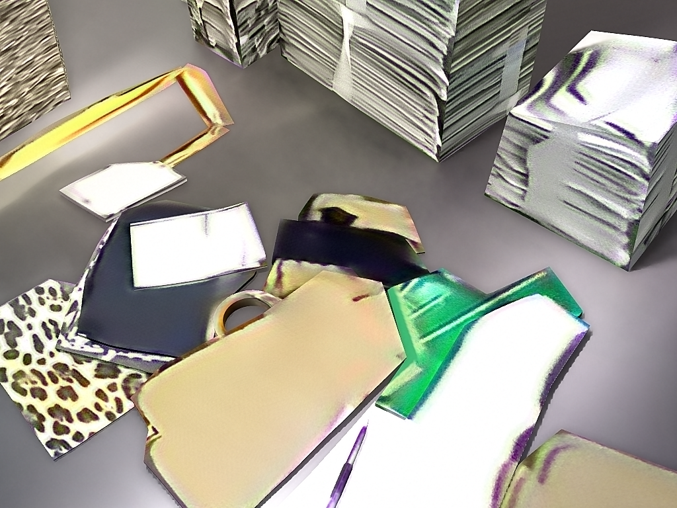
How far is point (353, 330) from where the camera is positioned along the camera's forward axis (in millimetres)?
950

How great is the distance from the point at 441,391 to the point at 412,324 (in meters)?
0.084

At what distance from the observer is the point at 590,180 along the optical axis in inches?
38.14

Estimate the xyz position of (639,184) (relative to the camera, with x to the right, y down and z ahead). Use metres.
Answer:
(0.294, -0.067, 0.930)

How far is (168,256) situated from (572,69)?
47.7 centimetres

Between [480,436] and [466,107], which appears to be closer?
[480,436]

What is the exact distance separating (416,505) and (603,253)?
0.360m

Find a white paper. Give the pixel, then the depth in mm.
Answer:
(209, 233), 1045 mm

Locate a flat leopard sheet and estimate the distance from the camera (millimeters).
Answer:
(28, 338), 962 millimeters

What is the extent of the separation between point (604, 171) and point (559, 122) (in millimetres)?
66

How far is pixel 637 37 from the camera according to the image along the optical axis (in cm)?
103.3

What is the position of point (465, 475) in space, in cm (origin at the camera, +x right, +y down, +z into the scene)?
(11.4, 19.7, 85.1)

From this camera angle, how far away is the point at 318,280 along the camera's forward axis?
98.6cm

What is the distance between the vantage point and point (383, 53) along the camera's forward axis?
42.96 inches

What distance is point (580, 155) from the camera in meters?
0.957

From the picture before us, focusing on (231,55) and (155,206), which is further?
(231,55)

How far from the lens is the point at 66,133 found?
3.825 ft

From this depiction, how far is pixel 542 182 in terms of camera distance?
3.331ft

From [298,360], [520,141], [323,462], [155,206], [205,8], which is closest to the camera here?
[323,462]

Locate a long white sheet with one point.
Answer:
[484, 438]
